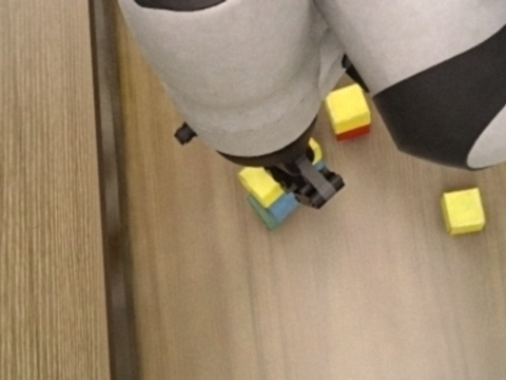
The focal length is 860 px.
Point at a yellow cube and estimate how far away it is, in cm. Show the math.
Pixel: (344, 118)
Endpoints: (329, 114), (366, 102)
Size in pixels = sqrt((366 - 329)^2 + (114 - 102)^2) = 39 px
True size: about 3.3 cm
Depth = focal length * true size / size in pixels = 860 * 3.3 / 39 = 72.8 cm
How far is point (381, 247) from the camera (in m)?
0.74
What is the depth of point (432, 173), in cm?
74.9
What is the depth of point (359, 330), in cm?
72.4
